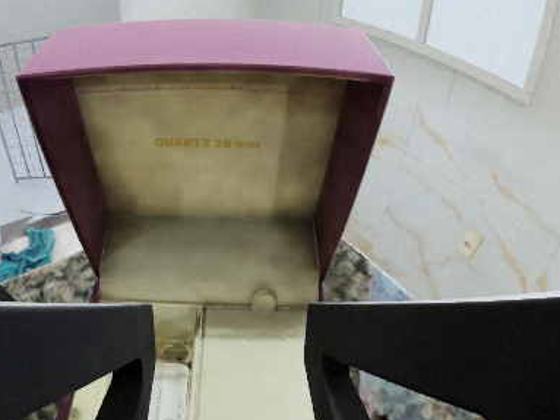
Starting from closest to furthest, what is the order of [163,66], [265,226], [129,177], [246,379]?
[163,66] < [246,379] < [129,177] < [265,226]

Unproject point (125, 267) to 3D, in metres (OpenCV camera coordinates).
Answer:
(-0.072, 0.026, 0.164)

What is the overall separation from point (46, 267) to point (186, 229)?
126 millimetres

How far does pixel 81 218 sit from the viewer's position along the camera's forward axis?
139 mm

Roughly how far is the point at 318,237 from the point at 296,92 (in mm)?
72

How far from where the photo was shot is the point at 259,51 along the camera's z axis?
101mm

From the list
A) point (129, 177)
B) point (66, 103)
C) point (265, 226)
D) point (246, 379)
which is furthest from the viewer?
point (265, 226)

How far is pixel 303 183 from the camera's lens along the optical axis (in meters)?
0.17

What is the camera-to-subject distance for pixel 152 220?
180 mm

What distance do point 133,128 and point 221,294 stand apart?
0.272 ft

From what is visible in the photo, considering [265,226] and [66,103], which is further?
[265,226]

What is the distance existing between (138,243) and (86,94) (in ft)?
0.25

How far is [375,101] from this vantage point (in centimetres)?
11.1

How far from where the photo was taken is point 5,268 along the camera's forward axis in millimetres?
1489

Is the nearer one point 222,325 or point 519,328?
point 519,328

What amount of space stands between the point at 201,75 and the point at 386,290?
18.6 cm

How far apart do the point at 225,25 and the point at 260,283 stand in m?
0.11

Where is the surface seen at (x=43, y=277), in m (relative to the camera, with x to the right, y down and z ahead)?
(-0.158, 0.045, 0.216)

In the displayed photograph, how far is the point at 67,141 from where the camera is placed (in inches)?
4.85

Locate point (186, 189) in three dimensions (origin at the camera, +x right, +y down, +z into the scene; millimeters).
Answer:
(-43, -10, 171)

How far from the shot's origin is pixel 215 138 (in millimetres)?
152

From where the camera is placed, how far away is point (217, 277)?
169 mm

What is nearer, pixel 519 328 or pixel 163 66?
pixel 519 328
